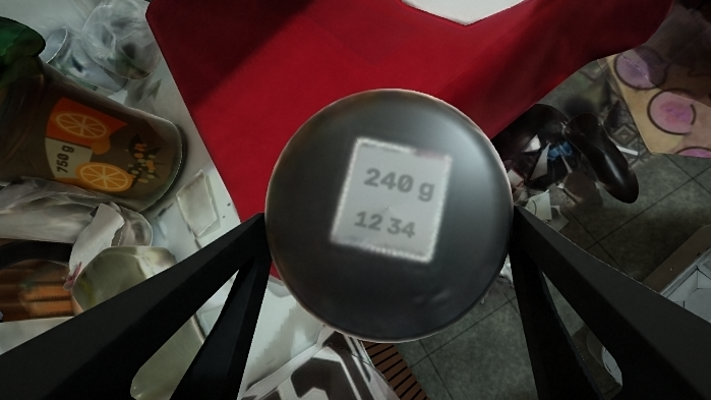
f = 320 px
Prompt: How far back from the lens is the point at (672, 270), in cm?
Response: 64.7

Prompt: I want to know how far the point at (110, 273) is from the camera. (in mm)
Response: 415

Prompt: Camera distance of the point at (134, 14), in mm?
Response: 568

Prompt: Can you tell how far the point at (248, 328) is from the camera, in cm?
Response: 10.9

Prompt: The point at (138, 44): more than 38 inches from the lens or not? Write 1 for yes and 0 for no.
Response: 0

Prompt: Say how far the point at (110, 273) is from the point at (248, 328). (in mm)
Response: 385

